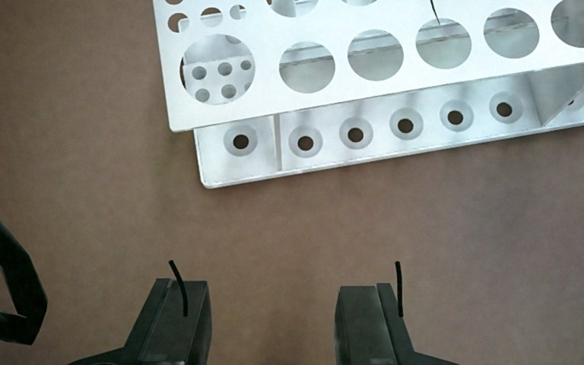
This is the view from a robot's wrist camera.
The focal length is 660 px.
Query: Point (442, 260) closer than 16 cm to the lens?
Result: No
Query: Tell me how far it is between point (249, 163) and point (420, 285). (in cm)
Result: ~11.1 cm
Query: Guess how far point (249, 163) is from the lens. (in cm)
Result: Roughly 35.7 cm.
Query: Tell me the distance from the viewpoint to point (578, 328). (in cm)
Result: Roughly 34.0 cm from the viewpoint.
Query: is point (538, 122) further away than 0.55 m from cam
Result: No
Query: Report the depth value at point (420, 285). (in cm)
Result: 34.5 cm or so.
